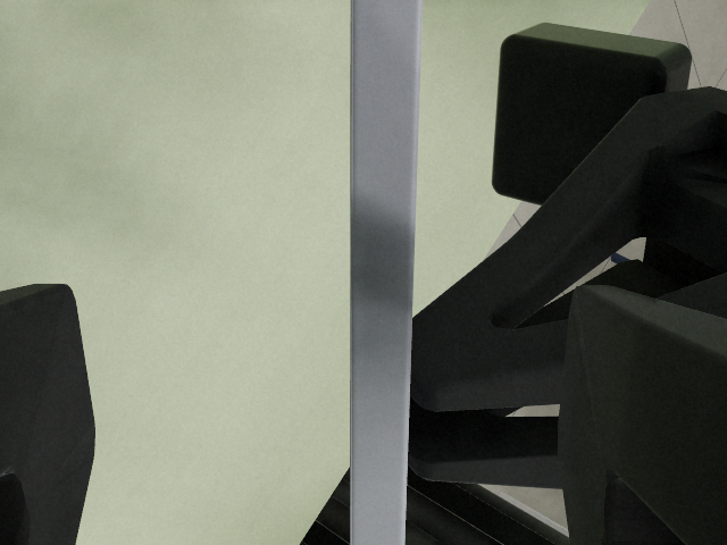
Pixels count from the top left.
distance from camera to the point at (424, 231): 48.3 centimetres
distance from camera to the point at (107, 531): 40.0 centimetres
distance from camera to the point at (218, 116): 37.0 centimetres
